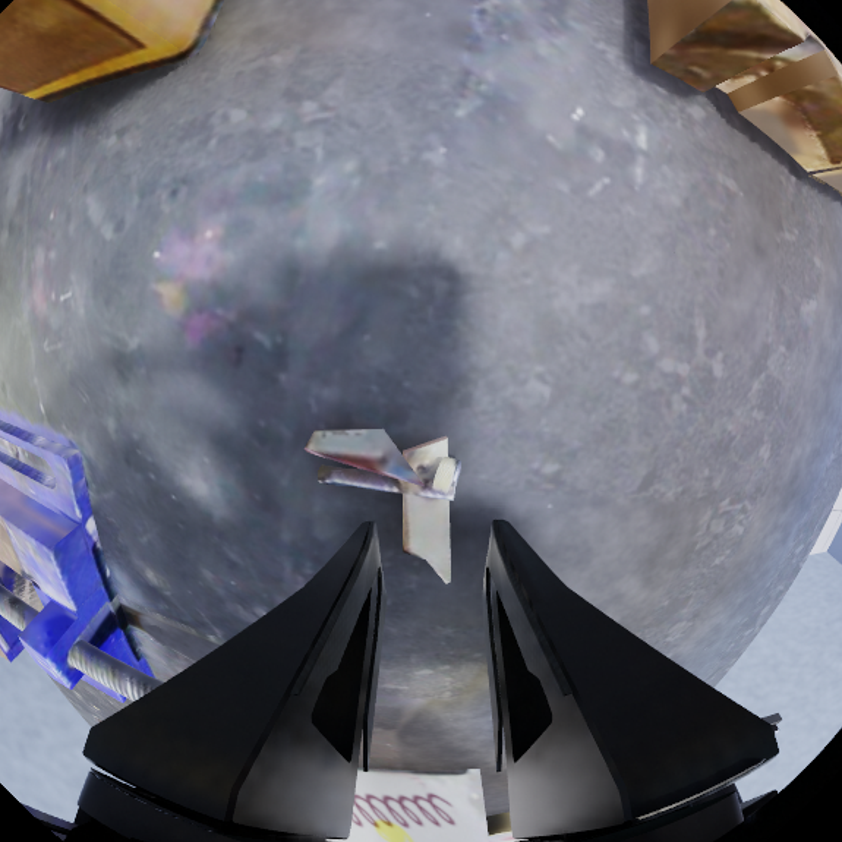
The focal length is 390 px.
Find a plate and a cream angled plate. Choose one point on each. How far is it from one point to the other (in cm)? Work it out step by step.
Plate: pixel (341, 445), depth ≈ 9.1 cm
Cream angled plate: pixel (425, 545), depth ≈ 10.1 cm
Offset across the image ≈ 3.5 cm
Depth offset = 10.1 - 9.1 = 1.0 cm
Total distance = sqrt(offset across the image^2 + depth offset^2) = sqrt(3.5^2 + 1.0^2) = 3.6 cm
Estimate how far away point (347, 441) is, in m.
0.091
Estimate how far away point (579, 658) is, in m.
0.041
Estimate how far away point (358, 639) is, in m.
0.078
